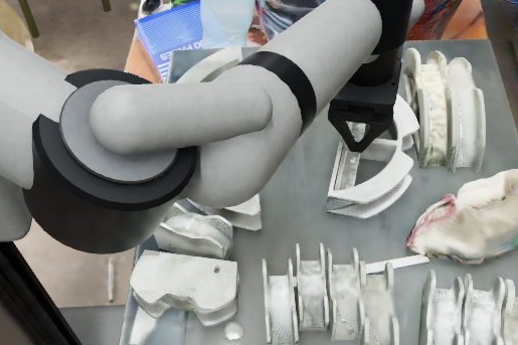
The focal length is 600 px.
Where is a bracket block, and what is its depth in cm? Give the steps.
Location: (204, 294)
Edges: (128, 282), (238, 297)
Size in the image = √((238 − 128)² + (297 − 282)²) = 111 px
Physical size ≈ 11.8 cm
Depth = focal length × physical size ÷ size in the image = 600 × 11.8 ÷ 111 = 63.8 cm
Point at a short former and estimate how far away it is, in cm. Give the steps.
Location: (276, 322)
Edges: (265, 308), (295, 306)
Size in the image = √((295 − 265)² + (308 − 306)²) = 30 px
Physical size ≈ 2.9 cm
Depth = focal length × physical size ÷ size in the image = 600 × 2.9 ÷ 30 = 58.0 cm
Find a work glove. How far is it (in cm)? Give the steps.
Location: (467, 222)
Edges: (459, 190), (482, 260)
Size in the image = √((482 − 459)² + (260 − 190)²) = 74 px
Physical size ≈ 8.3 cm
Depth = focal length × physical size ÷ size in the image = 600 × 8.3 ÷ 74 = 67.3 cm
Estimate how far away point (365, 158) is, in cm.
74.0
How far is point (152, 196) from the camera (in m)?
0.302
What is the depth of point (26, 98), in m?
0.299
